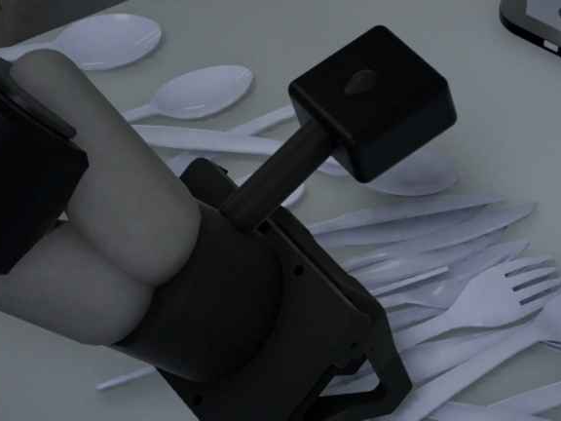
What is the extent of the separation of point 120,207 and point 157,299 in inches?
1.43

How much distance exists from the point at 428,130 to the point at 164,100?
29.8 cm

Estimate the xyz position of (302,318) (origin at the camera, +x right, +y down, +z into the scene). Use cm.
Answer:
(0.7, 3.6, 73.4)

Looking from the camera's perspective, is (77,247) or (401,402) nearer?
(77,247)

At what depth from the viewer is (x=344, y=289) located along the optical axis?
0.737 metres

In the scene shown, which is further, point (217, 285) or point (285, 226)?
point (285, 226)

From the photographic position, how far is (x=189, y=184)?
78.5 cm

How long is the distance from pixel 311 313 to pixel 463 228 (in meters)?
0.225

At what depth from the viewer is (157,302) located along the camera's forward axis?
713 millimetres

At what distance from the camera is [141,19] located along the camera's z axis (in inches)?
41.39

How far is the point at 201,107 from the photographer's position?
101.5cm

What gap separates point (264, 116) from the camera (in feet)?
3.272

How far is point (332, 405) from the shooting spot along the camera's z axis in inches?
31.28

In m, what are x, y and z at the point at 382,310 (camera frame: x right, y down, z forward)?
(0.035, 0.034, 0.757)

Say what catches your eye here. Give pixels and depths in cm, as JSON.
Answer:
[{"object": "white plastic fork", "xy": [477, 301], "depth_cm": 88.5}, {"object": "white plastic spoon", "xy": [204, 89], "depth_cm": 102.5}, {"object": "white plastic knife", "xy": [471, 232], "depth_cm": 93.9}]

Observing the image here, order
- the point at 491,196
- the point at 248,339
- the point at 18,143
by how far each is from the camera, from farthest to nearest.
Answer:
1. the point at 491,196
2. the point at 248,339
3. the point at 18,143

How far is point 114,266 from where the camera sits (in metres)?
0.704
